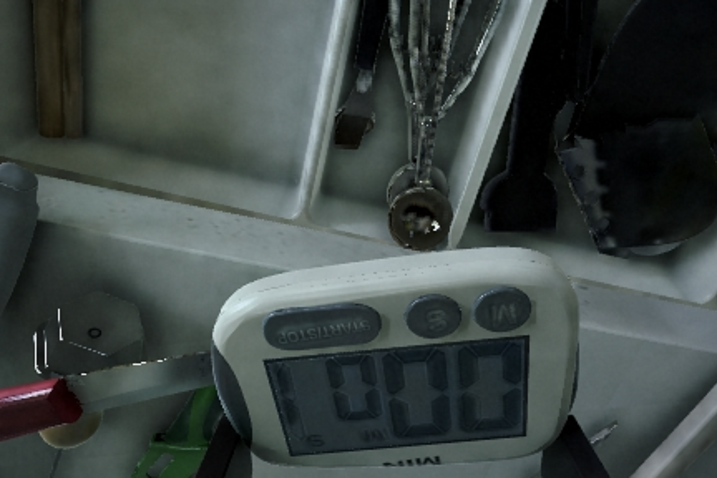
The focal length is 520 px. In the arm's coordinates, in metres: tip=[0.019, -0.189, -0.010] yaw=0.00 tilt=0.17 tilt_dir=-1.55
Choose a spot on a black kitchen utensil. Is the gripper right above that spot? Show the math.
Black kitchen utensil: at (359, 123)
Spot straight below the gripper: (386, 293)
Offset right in the image ≈ -0.013 m
Offset up in the image ≈ 0.033 m
Image right, in the arm's axes = (cos(yaw), sin(yaw)) = (cos(0.00), sin(0.00)) = (1.000, 0.000)
Image up, in the arm's axes = (-sin(yaw), cos(yaw)) = (0.000, 1.000)
Move = offset right · image right + offset up · image up = -0.013 · (1.000, 0.000) + 0.033 · (0.000, 1.000) = (-0.013, 0.033) m
Goal = tip + move = (0.019, -0.189) + (-0.013, 0.033) = (0.006, -0.156) m
Length of the move = √((-0.013)² + 0.033²) = 0.035 m
Lined up (within 0.02 m)? 0.035 ≥ 0.02, so no
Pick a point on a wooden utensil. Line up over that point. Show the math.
Wooden utensil: at (43, 52)
Spot straight below the gripper: (386, 293)
Offset right in the image ≈ -0.199 m
Offset up in the image ≈ 0.077 m
Image right, in the arm's axes = (cos(yaw), sin(yaw)) = (cos(0.00), sin(0.00)) = (1.000, 0.000)
Image up, in the arm's axes = (-sin(yaw), cos(yaw)) = (0.000, 1.000)
Move = offset right · image right + offset up · image up = -0.199 · (1.000, 0.000) + 0.077 · (0.000, 1.000) = (-0.199, 0.077) m
Goal = tip + move = (0.019, -0.189) + (-0.199, 0.077) = (-0.180, -0.112) m
Length of the move = √((-0.199)² + 0.077²) = 0.213 m
Lined up before moving (within 0.02 m)? 0.213 ≥ 0.02, so no
